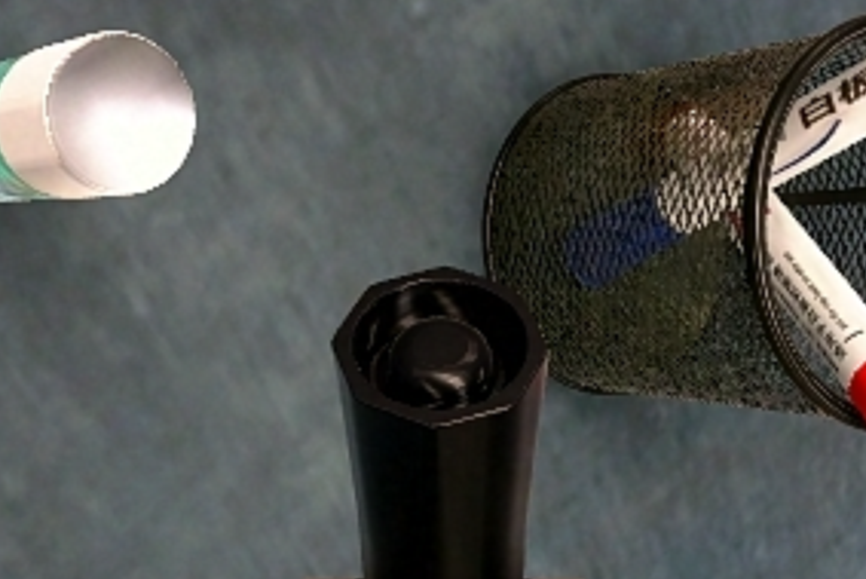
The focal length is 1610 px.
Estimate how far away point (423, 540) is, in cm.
12.9
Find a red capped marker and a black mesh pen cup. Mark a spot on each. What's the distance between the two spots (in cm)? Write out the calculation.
Red capped marker: pixel (821, 314), depth ≈ 34.4 cm
Black mesh pen cup: pixel (515, 240), depth ≈ 38.7 cm
Gap across the image ≈ 6.7 cm
Depth gap = 38.7 - 34.4 = 4.3 cm
Distance = sqrt(gap across the image^2 + depth gap^2) = sqrt(6.7^2 + 4.3^2) = 8.0 cm
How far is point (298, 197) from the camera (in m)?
0.369
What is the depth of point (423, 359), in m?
0.122
